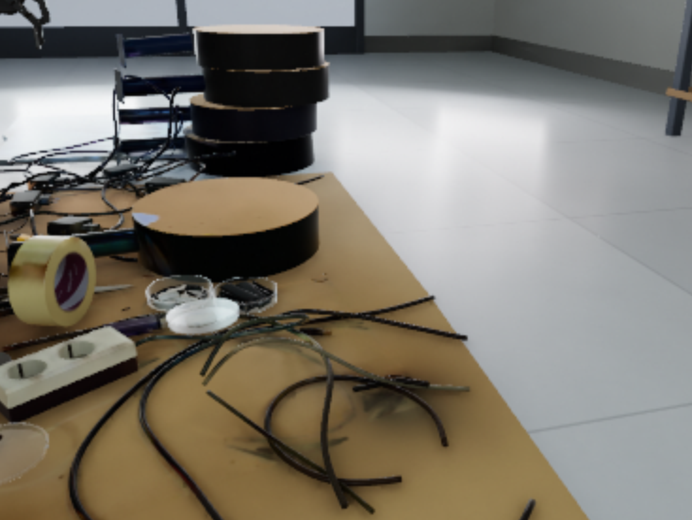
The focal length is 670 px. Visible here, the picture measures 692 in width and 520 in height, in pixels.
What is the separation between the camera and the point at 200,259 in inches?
40.77

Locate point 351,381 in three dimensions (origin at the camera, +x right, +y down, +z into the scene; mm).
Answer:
(10, 141, 795)

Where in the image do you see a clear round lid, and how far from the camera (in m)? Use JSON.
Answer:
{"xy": [16, 455], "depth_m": 0.691}

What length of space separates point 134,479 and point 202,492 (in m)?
0.074

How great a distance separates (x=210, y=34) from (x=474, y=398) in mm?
1083

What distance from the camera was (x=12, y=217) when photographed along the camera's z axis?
52.71 inches

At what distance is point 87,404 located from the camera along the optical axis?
769 mm

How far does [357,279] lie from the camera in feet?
3.458

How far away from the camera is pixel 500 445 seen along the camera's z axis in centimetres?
68.1

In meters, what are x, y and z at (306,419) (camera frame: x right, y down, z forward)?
(-0.039, 0.169, 0.732)

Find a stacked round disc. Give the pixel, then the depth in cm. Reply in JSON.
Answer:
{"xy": [300, 83], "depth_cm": 153.4}

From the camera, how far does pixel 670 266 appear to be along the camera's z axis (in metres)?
1.087

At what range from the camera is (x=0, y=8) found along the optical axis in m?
1.234

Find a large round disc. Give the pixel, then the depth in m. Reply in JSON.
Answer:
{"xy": [234, 217], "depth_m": 1.090}

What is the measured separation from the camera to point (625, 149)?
1824 millimetres

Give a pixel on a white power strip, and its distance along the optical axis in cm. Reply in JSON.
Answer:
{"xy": [19, 396], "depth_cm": 73.2}
